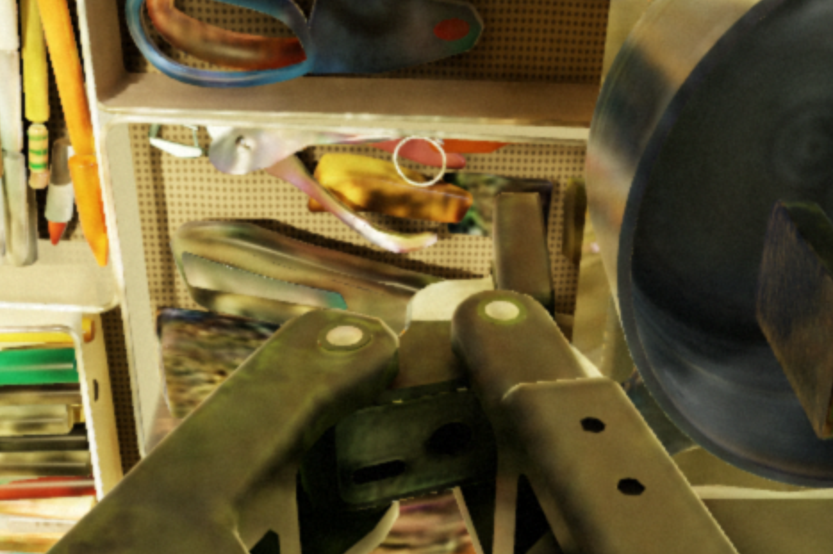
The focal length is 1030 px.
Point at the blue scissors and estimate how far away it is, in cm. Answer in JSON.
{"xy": [341, 25], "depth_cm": 36.8}
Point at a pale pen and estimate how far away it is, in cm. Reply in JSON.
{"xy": [0, 20], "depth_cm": 33.7}
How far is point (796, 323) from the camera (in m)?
0.153
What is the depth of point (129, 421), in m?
0.461
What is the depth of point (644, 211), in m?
0.219
